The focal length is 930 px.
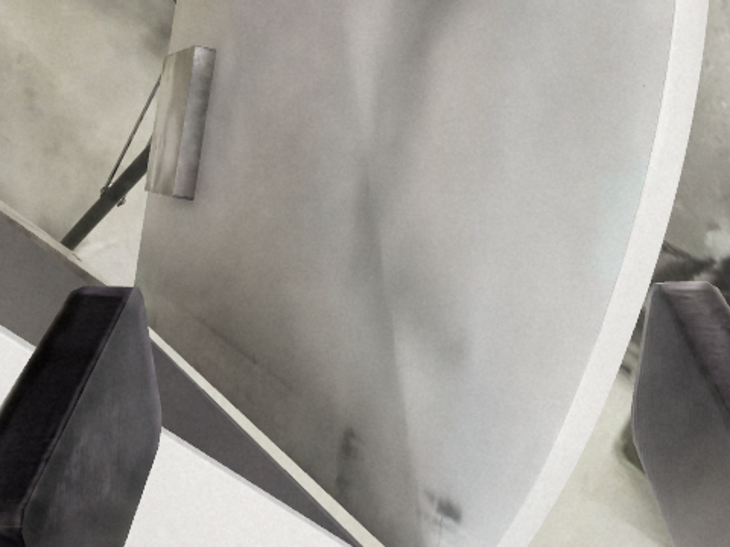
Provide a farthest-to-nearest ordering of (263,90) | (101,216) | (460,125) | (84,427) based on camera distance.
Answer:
(101,216), (263,90), (460,125), (84,427)

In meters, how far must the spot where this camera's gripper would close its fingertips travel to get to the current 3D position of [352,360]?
0.201

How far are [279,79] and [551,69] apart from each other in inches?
8.43

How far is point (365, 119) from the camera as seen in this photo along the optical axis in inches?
12.79

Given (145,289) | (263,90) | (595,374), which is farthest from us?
(145,289)

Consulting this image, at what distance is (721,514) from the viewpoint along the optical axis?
0.082 meters

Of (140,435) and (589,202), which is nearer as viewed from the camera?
(140,435)

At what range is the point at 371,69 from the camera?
1.067ft

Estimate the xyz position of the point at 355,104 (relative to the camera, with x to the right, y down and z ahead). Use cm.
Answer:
(-0.4, -6.1, 33.5)

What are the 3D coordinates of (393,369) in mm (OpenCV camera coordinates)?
(9, 29, 283)

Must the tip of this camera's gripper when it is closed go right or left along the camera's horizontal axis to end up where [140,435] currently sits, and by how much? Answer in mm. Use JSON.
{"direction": "left", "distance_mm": 28}

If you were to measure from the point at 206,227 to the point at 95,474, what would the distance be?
42.1cm

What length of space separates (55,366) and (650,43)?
0.491 feet

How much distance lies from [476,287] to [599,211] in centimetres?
5.1

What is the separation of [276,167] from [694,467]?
1.091 ft

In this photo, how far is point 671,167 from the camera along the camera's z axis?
19.2cm

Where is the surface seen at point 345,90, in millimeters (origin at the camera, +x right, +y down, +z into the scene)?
(-7, -68, 345)

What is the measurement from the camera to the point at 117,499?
9.5 centimetres

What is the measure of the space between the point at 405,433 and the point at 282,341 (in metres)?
0.115

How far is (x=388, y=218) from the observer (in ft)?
0.979

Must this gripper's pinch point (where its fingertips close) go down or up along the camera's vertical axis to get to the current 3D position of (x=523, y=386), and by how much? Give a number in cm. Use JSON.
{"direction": "down", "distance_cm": 2.0}

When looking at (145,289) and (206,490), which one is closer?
(206,490)

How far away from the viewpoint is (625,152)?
19.7 centimetres

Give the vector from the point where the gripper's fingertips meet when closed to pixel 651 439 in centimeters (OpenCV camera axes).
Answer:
(2.9, 1.1, -0.8)

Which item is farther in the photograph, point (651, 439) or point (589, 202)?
point (589, 202)

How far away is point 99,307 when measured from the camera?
3.81 inches

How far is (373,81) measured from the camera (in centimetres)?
32.3
